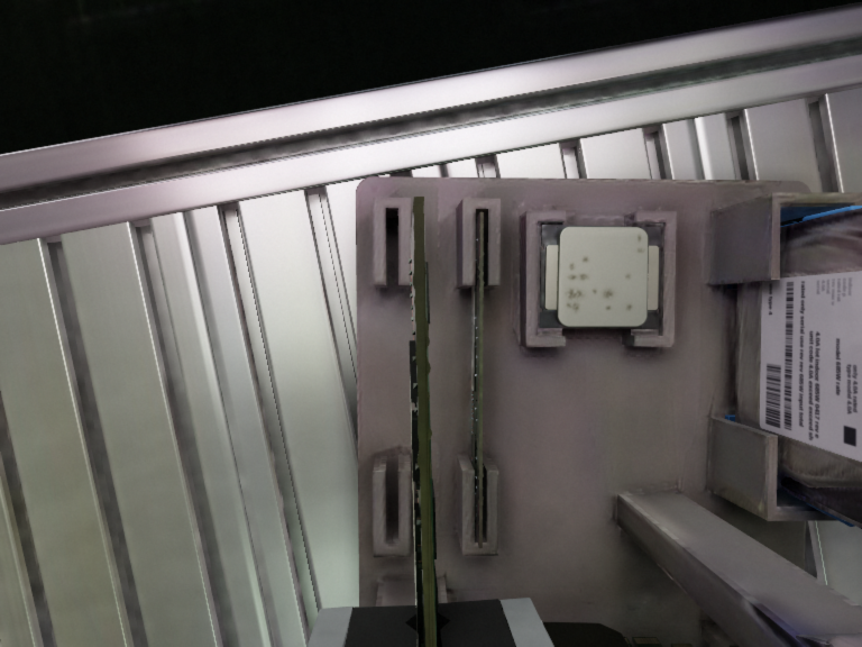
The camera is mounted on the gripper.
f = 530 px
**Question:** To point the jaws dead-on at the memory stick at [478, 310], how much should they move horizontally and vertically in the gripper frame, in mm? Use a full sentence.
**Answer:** To center the memory stick at [478, 310] on the tool axis, the gripper moves 25 millimeters to the right and 61 millimeters up.

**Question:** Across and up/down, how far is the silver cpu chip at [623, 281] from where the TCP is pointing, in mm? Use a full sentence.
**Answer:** Lining the jaws up with the silver cpu chip at [623, 281] requires a translation of 89 millimeters to the right and 74 millimeters up.

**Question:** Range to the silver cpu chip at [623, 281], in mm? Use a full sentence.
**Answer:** Looking through the camera, the silver cpu chip at [623, 281] is about 227 millimeters away.

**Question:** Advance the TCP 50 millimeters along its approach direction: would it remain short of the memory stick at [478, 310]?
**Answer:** yes

